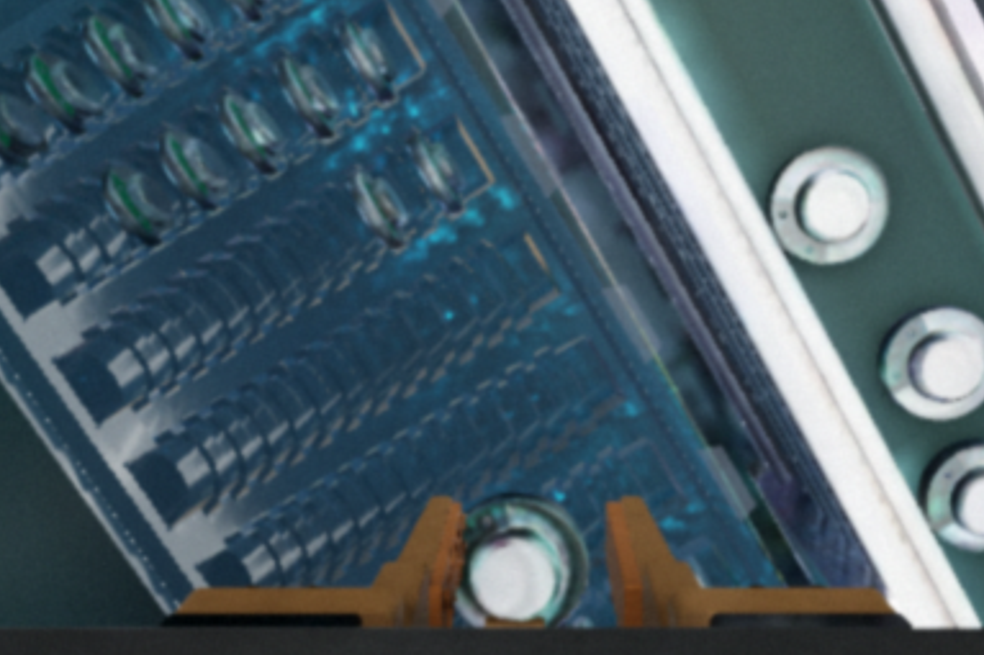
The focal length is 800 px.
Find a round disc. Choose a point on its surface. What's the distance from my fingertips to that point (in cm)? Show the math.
Where the fingertips would meet: at (536, 530), depth ≈ 16.2 cm
Round disc: at (376, 57), depth ≈ 28.4 cm
Forward = object depth - fingertip depth = 28.4 - 16.2 = 12.2 cm
Right of the fingertips ≈ -5.7 cm
Down from the fingertips ≈ -13.0 cm
Straight-line distance = √(forward² + right² + down²) = √(12.2² + (-5.7)² + (-13.0)²) = 18.7 cm
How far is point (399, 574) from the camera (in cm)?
12.2
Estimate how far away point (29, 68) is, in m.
0.280
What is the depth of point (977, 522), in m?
0.228
